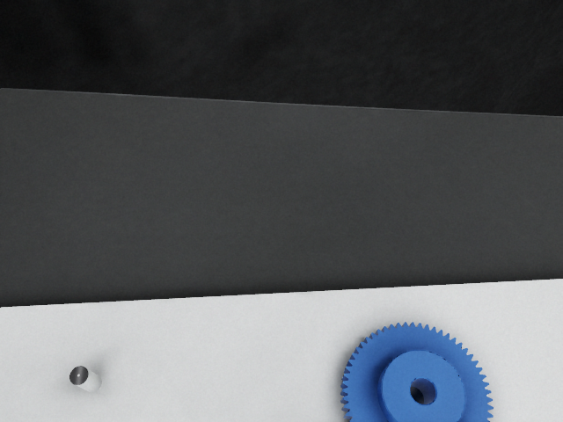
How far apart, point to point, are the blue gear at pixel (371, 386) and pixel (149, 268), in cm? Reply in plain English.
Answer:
The distance separating the blue gear at pixel (371, 386) and pixel (149, 268) is roughly 12.4 cm.
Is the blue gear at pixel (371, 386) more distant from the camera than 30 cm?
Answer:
No
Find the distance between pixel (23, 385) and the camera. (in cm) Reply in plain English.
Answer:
The depth of pixel (23, 385) is 22.9 cm.
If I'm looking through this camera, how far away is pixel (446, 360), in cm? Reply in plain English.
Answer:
Pixel (446, 360) sits 21.3 cm from the camera.
